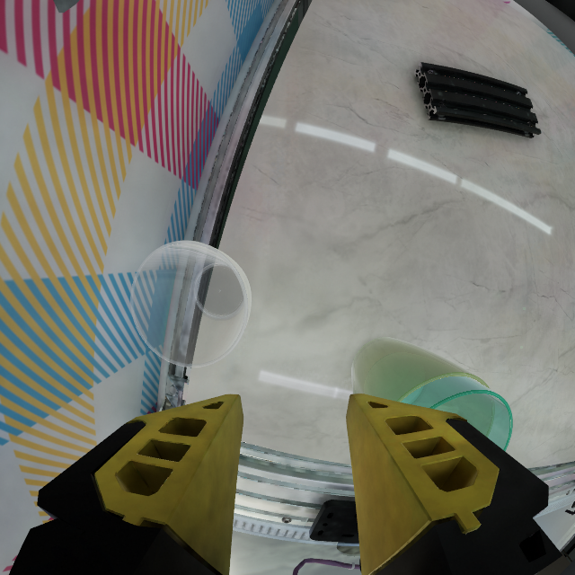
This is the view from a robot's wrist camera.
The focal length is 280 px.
(1) Would you say the pale green cup at pixel <408, 370> is behind the clear cup at pixel <211, 317>, depth-wise, from the camera's view? Return a boolean.
Solution: false
(2) Roughly how far is the black slotted bar at pixel <496, 103> from the pale green cup at pixel <408, 370> in the actual scene, in centimeters? Leave out the unit.
Solution: 28.0
(3) How far away from the viewer does the black slotted bar at pixel <496, 103> sit, in centimeters? Leave out the unit.
Solution: 18.7
(4) Say the depth of the spot at <278, 282>. Report lengths in centimeters. Leave out the unit.
Solution: 23.2
(5) Say the depth of the spot at <324, 464>. Report lengths in centimeters. Leave out the unit.
Solution: 27.0
